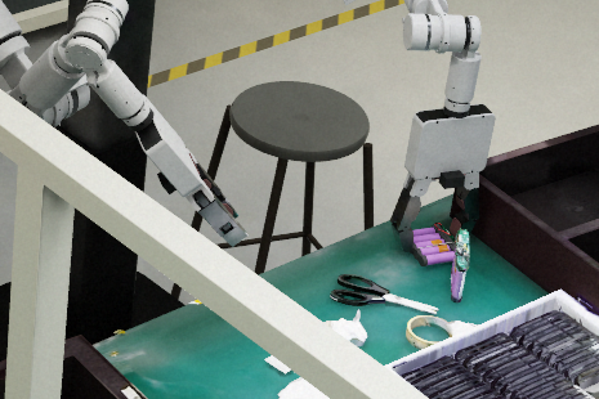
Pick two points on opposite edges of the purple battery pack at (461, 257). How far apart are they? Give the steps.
Real size ≈ 14.3 cm
Edge pixels: (456, 302), (465, 229)
Apparent size = sqrt((465 - 456)^2 + (302 - 229)^2) = 74 px
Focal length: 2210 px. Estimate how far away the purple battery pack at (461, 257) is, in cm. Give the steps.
Distance from the camera = focal length * real size / apparent size = 2210 * 14.3 / 74 = 427.1 cm
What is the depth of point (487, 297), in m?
4.09
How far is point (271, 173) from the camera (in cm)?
579.4
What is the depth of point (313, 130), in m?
4.81
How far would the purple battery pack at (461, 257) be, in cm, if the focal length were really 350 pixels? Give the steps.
Distance from the camera = focal length * real size / apparent size = 350 * 14.3 / 74 = 67.6 cm
